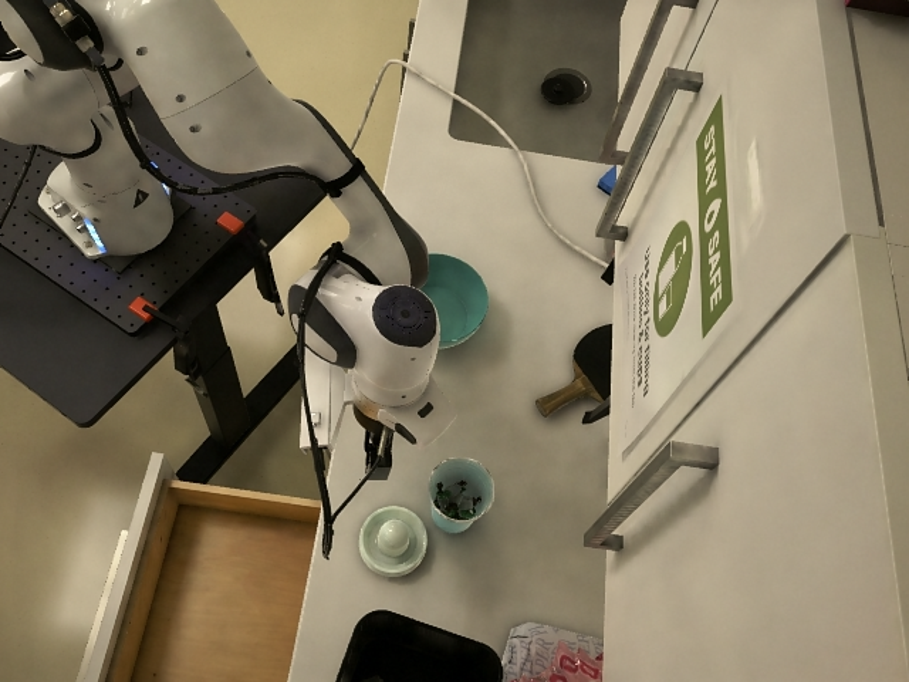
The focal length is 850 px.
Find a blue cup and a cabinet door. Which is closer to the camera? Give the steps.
Blue cup: pixel (475, 475), depth ≈ 123.3 cm
Cabinet door: pixel (779, 174), depth ≈ 52.1 cm
Depths: 52.1 < 123.3
Answer: cabinet door
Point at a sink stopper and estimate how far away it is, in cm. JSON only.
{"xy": [557, 91], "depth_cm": 190.1}
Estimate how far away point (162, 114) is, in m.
0.809
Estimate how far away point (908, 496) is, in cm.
36.1
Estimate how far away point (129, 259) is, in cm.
138.3
